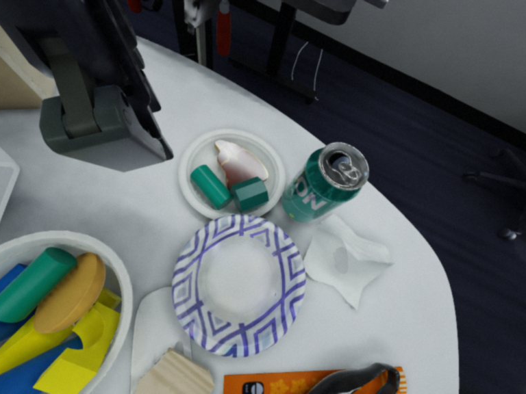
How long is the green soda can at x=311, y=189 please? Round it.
12 cm

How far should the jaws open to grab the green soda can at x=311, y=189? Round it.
6 cm

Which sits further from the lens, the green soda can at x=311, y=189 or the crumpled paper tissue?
the crumpled paper tissue

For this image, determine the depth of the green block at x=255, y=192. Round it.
27 cm

